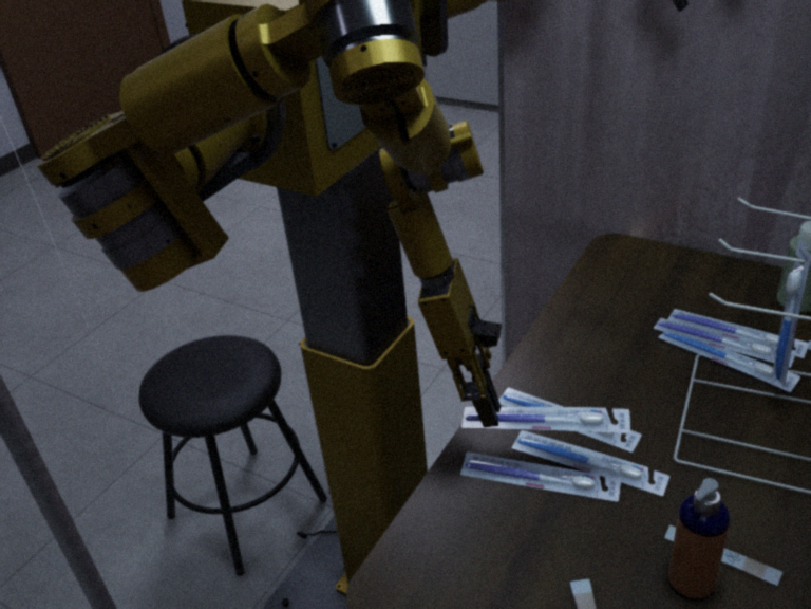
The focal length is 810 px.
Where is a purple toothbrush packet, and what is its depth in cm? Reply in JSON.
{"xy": [579, 420], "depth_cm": 108.0}
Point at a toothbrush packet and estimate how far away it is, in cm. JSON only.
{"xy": [545, 451], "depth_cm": 119.8}
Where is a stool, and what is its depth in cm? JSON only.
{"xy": [241, 368], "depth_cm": 185.3}
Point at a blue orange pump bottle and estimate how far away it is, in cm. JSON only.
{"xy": [687, 560], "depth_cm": 95.6}
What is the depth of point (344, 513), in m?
1.685
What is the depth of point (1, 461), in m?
2.333
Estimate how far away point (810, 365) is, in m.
1.313
